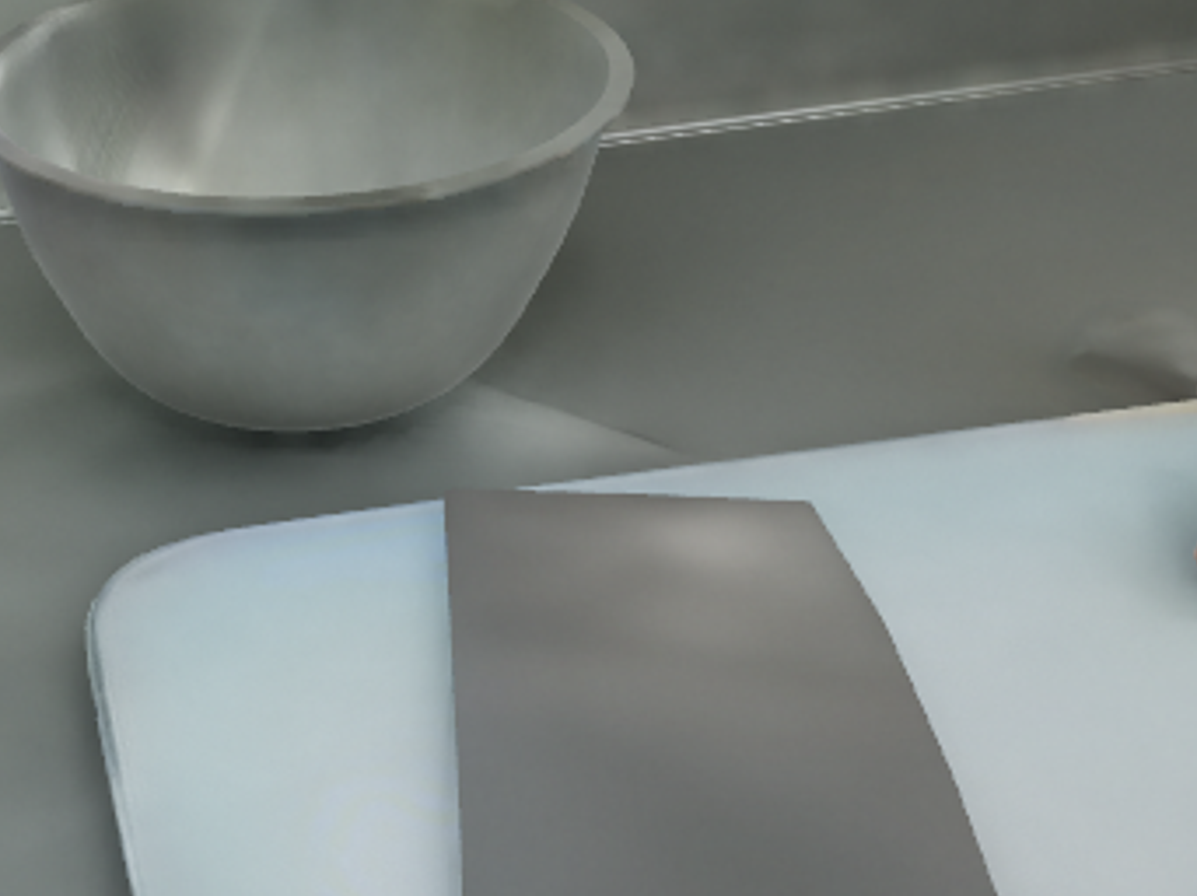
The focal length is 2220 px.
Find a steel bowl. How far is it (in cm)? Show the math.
Location: (309, 201)
Endpoints: (7, 196), (581, 196)
Apparent size = 581 - 7 = 574 px
Actual size ≈ 13.5 cm
Distance = focal length × actual size / apparent size = 2220 × 13.5 / 574 = 52.2 cm
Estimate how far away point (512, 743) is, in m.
0.406
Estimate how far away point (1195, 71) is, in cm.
76.1
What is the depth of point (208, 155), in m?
0.628
